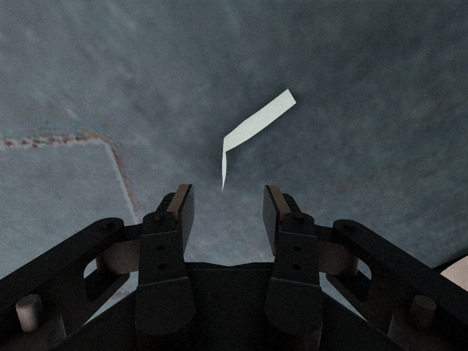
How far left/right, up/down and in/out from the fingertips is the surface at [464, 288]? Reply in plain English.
That's 0.190 m to the right, 0.095 m down and 0.041 m forward.
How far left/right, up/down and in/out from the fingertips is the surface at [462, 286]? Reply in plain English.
That's 0.189 m to the right, 0.094 m down and 0.042 m forward.
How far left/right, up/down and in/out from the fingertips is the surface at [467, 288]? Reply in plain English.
That's 0.191 m to the right, 0.093 m down and 0.039 m forward.
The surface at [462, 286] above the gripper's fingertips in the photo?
No.
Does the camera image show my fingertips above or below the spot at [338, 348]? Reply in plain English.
The fingertips appear above the spot at [338, 348] in the camera image.
